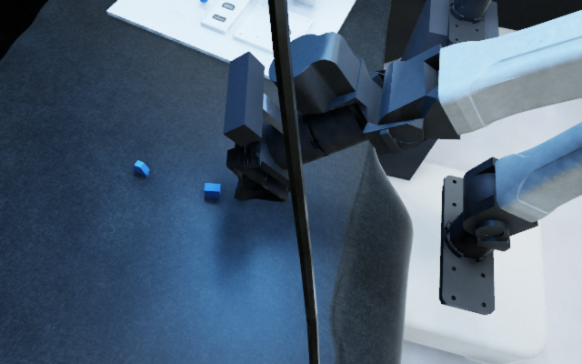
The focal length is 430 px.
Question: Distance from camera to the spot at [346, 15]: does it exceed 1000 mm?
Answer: No.

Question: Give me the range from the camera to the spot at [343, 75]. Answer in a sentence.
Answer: It's about 367 mm away.

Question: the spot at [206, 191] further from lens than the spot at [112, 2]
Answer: No.

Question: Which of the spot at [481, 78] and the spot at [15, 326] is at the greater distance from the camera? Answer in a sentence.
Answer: The spot at [15, 326] sits farther back.

